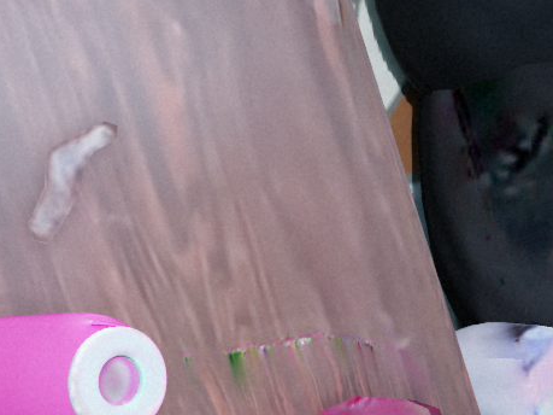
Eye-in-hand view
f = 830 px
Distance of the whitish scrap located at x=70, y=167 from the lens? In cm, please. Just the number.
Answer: 34.0
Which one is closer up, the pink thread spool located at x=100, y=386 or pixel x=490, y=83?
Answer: pink thread spool located at x=100, y=386
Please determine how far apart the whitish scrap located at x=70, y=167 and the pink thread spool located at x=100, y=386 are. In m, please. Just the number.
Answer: 0.135
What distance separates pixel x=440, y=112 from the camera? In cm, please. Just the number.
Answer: 145.0
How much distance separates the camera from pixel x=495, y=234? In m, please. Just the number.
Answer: 1.336
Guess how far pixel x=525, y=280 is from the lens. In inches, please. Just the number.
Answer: 52.4
